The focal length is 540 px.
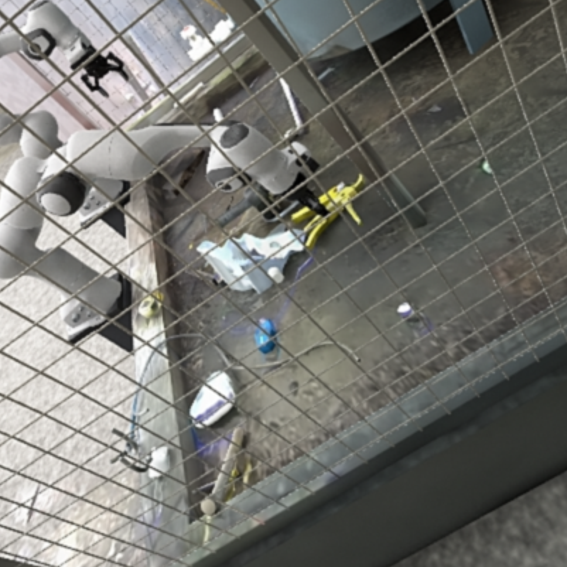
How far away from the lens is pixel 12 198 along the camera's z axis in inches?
52.48

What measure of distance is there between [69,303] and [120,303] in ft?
0.476

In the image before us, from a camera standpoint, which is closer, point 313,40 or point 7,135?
point 313,40

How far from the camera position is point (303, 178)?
4.184ft

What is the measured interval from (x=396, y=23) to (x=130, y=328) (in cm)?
120.3

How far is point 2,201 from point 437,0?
4.088 ft

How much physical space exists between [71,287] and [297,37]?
3.243 ft

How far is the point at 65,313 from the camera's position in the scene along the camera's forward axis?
5.497 ft

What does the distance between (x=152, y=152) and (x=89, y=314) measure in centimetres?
64.4

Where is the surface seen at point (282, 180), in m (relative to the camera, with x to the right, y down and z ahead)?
(-0.003, -0.235, 1.229)

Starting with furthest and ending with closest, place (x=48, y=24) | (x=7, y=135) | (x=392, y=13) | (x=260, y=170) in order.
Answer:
(x=7, y=135), (x=48, y=24), (x=392, y=13), (x=260, y=170)

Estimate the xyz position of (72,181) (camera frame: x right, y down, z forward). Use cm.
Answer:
(-48.0, -23.3, 124.7)

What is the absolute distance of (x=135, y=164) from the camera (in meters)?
1.226

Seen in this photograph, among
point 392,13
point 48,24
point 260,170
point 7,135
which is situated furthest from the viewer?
point 7,135

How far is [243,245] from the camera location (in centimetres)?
154.8

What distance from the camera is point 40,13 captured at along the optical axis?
1.657 metres

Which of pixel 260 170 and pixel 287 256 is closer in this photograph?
pixel 260 170

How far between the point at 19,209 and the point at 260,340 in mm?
678

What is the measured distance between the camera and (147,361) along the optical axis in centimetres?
147.9

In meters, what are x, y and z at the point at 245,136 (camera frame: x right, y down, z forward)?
(-0.081, -0.313, 1.148)

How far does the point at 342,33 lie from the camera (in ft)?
4.912

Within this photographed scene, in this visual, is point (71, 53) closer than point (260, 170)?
No

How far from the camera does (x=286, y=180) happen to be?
1.233m
